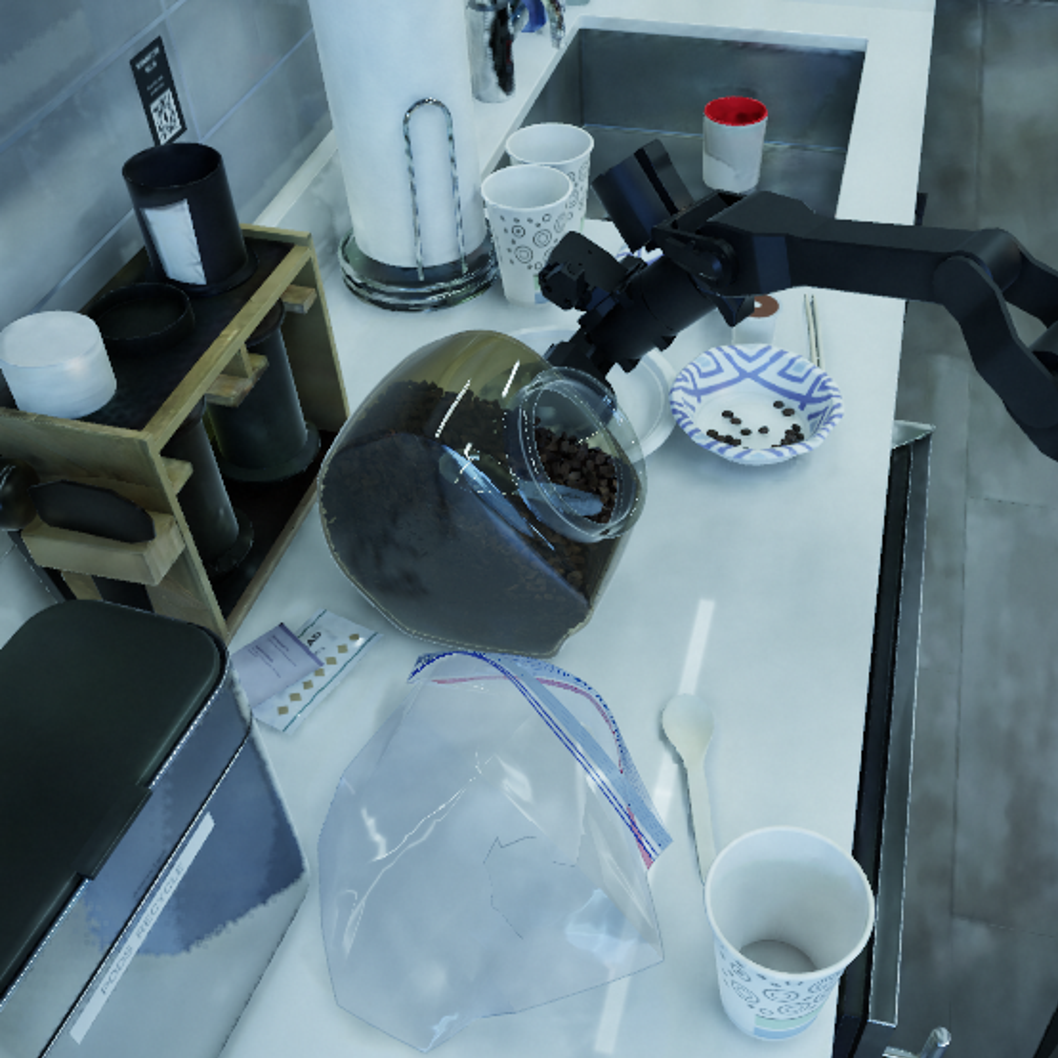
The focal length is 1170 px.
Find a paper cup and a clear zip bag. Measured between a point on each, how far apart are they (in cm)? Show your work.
Paper cup: pixel (810, 931), depth ≈ 68.3 cm
Clear zip bag: pixel (505, 864), depth ≈ 65.0 cm
Difference in the image plane ≈ 18.1 cm
Depth difference = 68.3 - 65.0 = 3.3 cm
Straight-line distance = √(difference in the image plane² + depth difference²) = √(18.1² + 3.3²) = 18.4 cm
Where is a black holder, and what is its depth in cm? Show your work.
Pixel: (193, 205)
Opposite edges: (173, 143), (208, 297)
Size in pixels = √((208 - 173)² + (297 - 143)²) = 158 px
Real size ≈ 11.0 cm
Depth = focal length · real size / size in pixels = 1170 · 11.0 / 158 = 81.5 cm
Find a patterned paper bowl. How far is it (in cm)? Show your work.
Pixel: (795, 382)
Opposite edges: (670, 403), (843, 403)
Size in pixels = 843 - 670 = 173 px
Real size ≈ 15.0 cm
Depth = focal length · real size / size in pixels = 1170 · 15.0 / 173 = 101.4 cm
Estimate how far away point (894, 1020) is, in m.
0.735
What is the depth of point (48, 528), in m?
0.766
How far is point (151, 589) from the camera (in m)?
0.843
